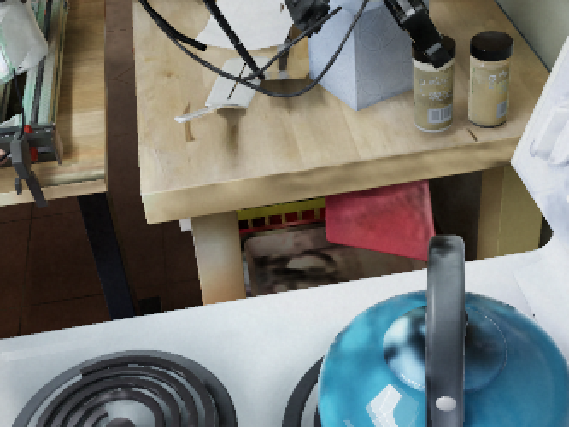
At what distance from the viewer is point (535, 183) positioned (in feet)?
2.69

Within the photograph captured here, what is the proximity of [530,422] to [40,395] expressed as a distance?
17.19 inches

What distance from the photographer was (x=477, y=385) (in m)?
0.66

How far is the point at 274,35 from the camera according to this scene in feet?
4.36

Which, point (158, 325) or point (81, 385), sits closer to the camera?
point (81, 385)

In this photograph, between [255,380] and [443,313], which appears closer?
[443,313]

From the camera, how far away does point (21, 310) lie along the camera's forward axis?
2.30 meters

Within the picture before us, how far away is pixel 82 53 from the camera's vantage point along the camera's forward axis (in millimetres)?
1490

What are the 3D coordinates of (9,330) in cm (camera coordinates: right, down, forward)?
(-66.8, 28.4, 224.8)

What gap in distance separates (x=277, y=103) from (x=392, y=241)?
235mm

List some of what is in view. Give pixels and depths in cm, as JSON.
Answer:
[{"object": "ginger jar", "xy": [486, 101], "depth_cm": 110.0}, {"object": "blue kettle", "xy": [380, 415], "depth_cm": 67.0}, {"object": "spice jar", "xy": [426, 84], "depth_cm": 107.3}, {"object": "spatula", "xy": [221, 94], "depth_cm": 123.4}]

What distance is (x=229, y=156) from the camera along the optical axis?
3.692 feet

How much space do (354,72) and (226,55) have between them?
25.2cm

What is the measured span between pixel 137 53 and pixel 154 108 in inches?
6.34

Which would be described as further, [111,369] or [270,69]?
[270,69]

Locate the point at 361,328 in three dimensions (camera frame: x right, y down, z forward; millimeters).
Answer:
(61, 91, 737)

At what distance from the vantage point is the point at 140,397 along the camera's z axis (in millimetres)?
823

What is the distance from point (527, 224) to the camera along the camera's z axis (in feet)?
4.21
